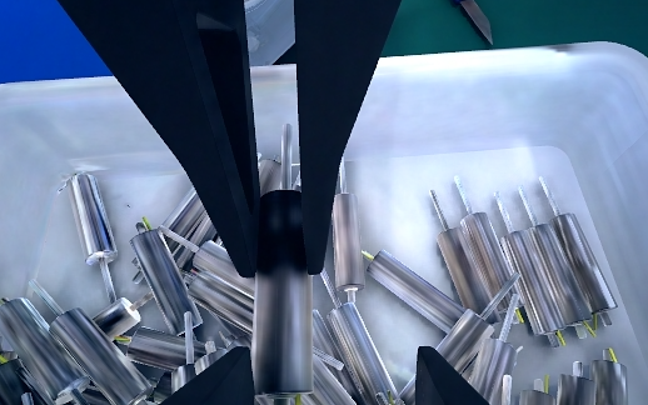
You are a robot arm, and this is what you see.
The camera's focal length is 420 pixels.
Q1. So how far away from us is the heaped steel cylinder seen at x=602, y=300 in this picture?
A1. Approximately 190 mm.

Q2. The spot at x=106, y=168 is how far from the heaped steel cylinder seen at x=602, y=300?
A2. Approximately 273 mm.

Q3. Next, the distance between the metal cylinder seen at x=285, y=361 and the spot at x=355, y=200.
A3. Approximately 138 mm.

